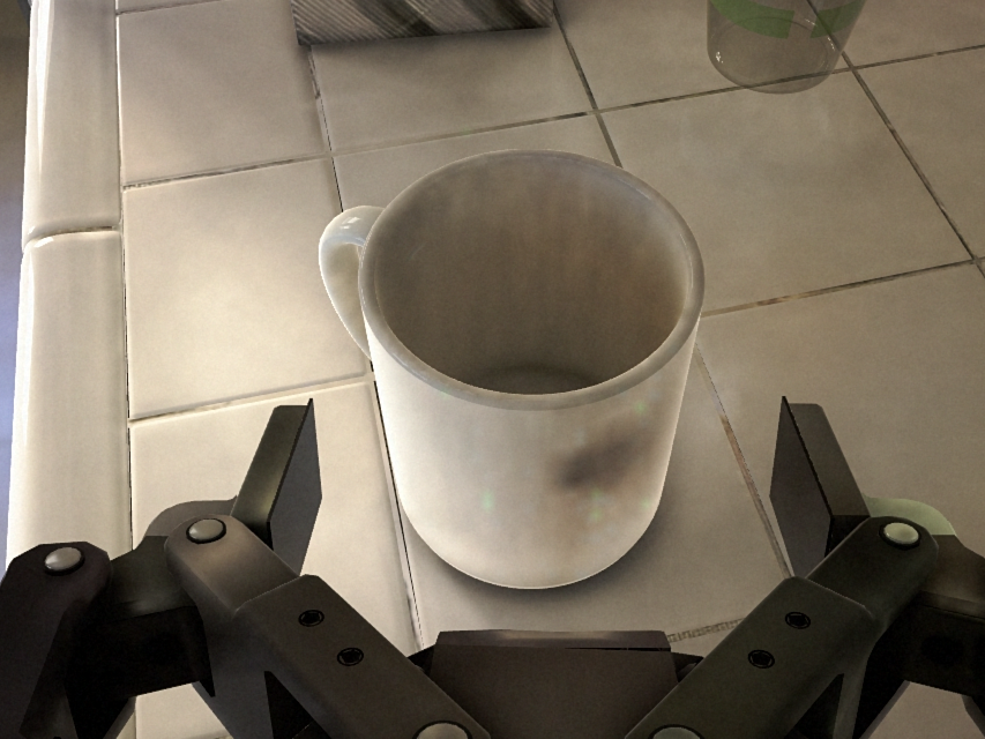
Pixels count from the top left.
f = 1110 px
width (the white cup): 85 mm
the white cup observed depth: 267 mm
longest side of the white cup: 120 mm
